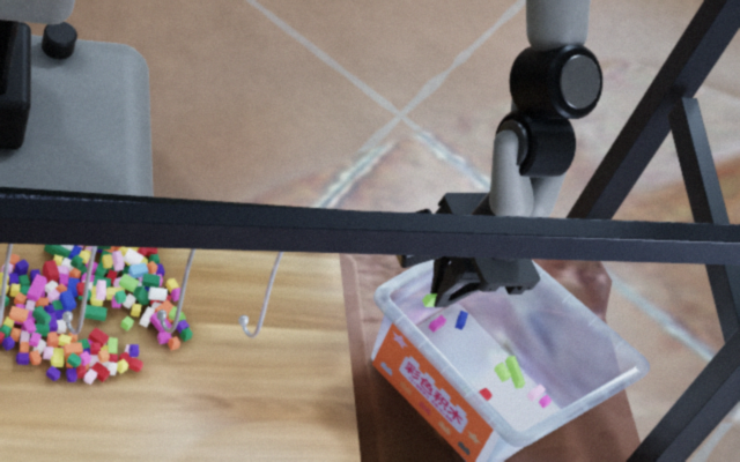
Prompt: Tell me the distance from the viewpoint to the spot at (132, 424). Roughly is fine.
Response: 1.9 m

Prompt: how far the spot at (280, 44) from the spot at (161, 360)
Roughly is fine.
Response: 1.0 m

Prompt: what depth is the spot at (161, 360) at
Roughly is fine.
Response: 1.9 m

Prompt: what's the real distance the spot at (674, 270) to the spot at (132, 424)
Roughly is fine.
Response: 1.1 m

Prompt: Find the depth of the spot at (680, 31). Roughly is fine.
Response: 3.0 m

